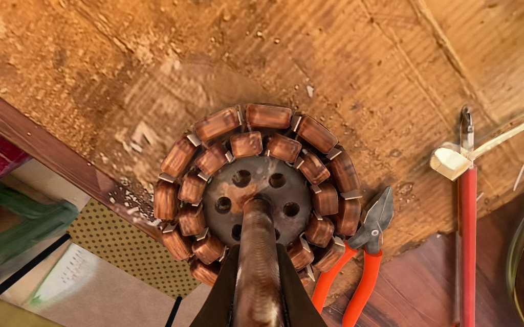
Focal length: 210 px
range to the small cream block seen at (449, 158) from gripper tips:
16.7 centimetres
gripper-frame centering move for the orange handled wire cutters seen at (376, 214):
10.2 centimetres right, 4.5 centimetres down
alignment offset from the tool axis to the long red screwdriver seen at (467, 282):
20.6 centimetres right, 12.3 centimetres down
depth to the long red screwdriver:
20.6 centimetres
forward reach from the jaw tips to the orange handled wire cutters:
6.7 centimetres
